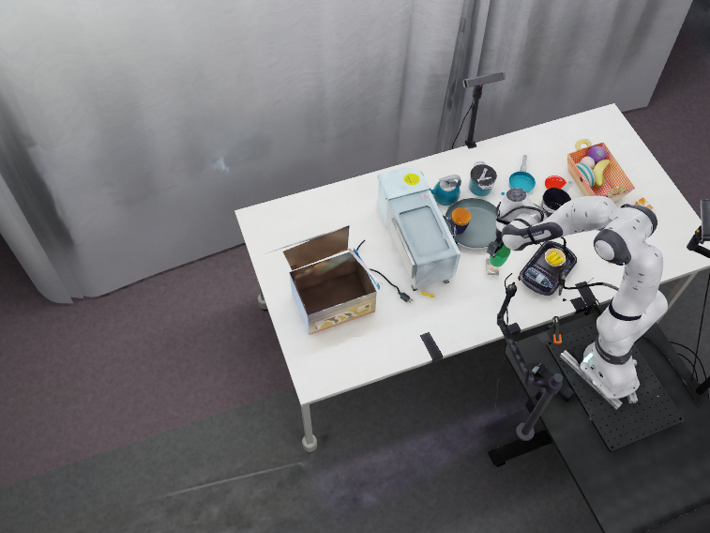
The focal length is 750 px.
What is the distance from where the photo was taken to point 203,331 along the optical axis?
3.73m

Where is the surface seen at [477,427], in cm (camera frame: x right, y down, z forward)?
(57.2, 74.9, 348.9)

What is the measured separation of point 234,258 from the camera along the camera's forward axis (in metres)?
3.96

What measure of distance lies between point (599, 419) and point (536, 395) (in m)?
0.23

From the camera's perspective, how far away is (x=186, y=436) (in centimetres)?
345.1

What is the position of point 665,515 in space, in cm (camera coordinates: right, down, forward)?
(102.9, 82.5, 248.5)

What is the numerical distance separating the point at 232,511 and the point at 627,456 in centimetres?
168.4

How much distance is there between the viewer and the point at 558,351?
279.8 cm

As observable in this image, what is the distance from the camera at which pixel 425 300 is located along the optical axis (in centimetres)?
294.6

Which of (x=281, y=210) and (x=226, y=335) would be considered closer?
(x=281, y=210)

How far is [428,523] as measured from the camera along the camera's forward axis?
128.40 inches

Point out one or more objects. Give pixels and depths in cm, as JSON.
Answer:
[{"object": "box", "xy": [326, 292], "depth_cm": 295.9}, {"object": "teal frying pan", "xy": [520, 180], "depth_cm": 325.8}, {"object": "light blue toaster oven", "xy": [441, 253], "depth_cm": 281.6}, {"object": "teal kettle", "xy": [442, 194], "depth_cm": 314.3}]

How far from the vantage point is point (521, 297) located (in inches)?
116.41

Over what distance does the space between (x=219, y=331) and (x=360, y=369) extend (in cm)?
117.0

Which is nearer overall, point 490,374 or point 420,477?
point 420,477

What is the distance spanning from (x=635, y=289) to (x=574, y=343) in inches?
22.22

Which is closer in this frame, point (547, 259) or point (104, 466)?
point (547, 259)

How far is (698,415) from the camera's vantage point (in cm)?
267.2
